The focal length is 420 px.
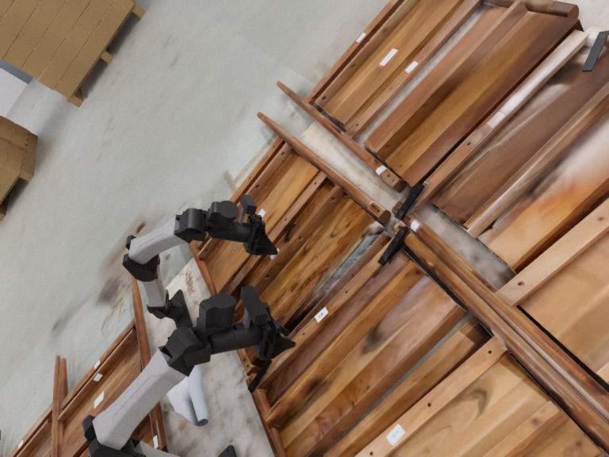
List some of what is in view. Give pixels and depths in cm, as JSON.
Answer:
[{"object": "brown wooden board", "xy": [420, 28], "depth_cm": 129.4}]

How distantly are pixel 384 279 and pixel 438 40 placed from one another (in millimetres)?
734

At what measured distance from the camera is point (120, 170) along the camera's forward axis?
2.71 meters

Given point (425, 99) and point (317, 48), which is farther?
point (317, 48)

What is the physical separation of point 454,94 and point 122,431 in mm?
1092

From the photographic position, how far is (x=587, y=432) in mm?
655

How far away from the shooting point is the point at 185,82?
8.528 feet

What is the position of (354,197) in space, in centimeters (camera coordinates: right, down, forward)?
(14.1, -8.8, 117.1)

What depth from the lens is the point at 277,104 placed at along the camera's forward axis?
5.832 feet

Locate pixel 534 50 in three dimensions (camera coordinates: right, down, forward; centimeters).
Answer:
(54.1, -42.0, 98.7)

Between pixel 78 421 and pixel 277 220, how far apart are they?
3.830 feet

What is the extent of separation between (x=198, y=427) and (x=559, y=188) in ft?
3.78

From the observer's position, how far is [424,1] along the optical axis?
4.474 feet

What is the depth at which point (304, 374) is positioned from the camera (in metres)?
1.01

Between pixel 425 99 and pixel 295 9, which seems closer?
pixel 425 99

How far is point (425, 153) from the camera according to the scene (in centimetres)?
107.7

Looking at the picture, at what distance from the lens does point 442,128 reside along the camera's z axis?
1.08m
